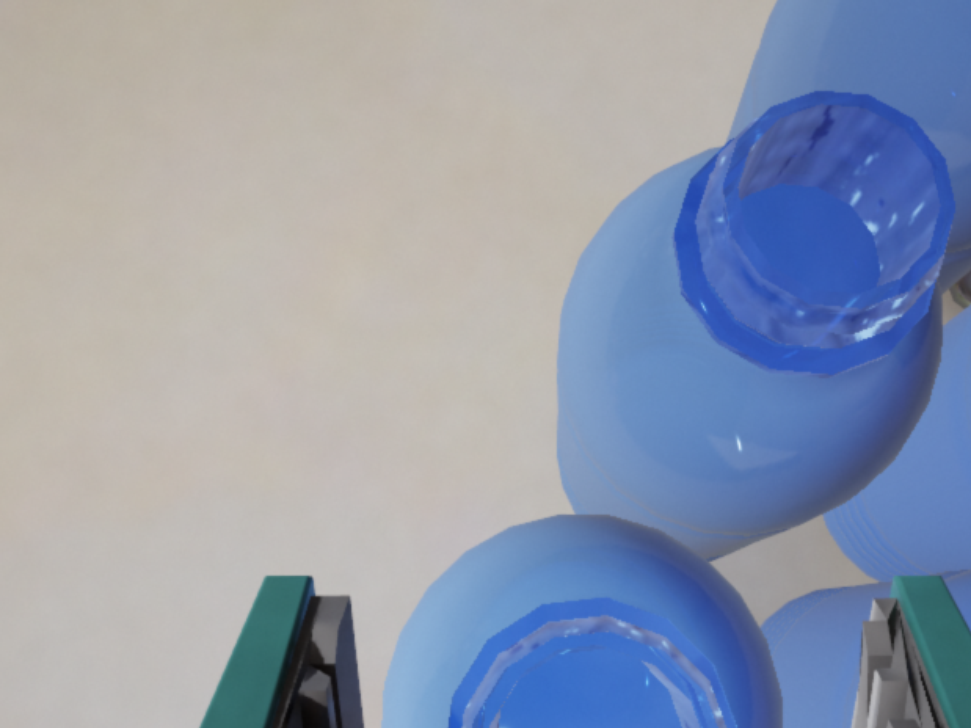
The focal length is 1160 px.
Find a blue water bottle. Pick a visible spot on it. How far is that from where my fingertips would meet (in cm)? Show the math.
Where the fingertips would meet: pixel (601, 688), depth ~ 10.3 cm
Blue water bottle: pixel (733, 391), depth ~ 14.7 cm
Forward = object depth - fingertip depth = 14.7 - 10.3 = 4.4 cm
Right of the fingertips ~ 1.8 cm
Down from the fingertips ~ -2.5 cm
Total distance = sqrt(forward**2 + right**2 + down**2) = sqrt(4.4**2 + 1.8**2 + (-2.5)**2) = 5.4 cm
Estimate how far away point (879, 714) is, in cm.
8.9
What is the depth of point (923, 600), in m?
0.095
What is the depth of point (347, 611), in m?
0.096
